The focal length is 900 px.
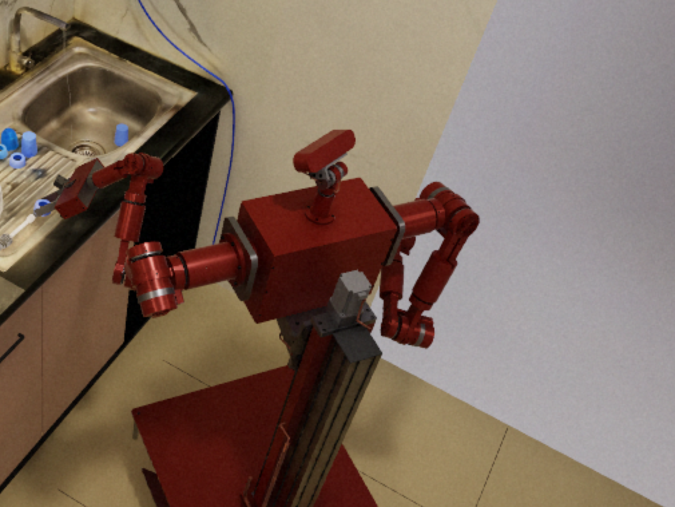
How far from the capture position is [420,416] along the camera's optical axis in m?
3.220

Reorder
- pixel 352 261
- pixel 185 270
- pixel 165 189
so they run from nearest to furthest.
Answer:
1. pixel 185 270
2. pixel 352 261
3. pixel 165 189

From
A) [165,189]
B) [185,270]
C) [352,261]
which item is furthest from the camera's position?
[165,189]

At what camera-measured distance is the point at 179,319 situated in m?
3.252

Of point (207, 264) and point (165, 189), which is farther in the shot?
point (165, 189)

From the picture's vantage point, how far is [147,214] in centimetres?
332.3

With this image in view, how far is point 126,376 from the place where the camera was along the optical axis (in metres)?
3.028

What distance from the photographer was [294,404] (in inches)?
83.33

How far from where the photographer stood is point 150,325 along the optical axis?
3.199 meters

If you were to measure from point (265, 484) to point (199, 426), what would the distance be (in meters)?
0.359

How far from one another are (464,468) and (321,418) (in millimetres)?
1168

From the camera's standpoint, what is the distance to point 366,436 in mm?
3107

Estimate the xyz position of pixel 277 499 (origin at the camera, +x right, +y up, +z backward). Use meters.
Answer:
(-0.162, -0.657, -2.416)

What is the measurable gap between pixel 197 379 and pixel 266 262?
131.5 cm

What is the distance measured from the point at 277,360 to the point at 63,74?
4.084 ft

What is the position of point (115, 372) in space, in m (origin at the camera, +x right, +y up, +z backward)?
(-0.758, -0.409, -3.028)

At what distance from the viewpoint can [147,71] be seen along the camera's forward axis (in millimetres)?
2790

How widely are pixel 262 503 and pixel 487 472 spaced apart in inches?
38.27

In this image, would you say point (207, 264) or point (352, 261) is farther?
point (352, 261)

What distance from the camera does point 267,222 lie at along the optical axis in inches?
75.35

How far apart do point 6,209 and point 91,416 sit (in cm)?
90.1

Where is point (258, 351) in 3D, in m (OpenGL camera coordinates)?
(-0.285, -0.351, -3.241)

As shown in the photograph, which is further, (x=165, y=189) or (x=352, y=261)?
(x=165, y=189)
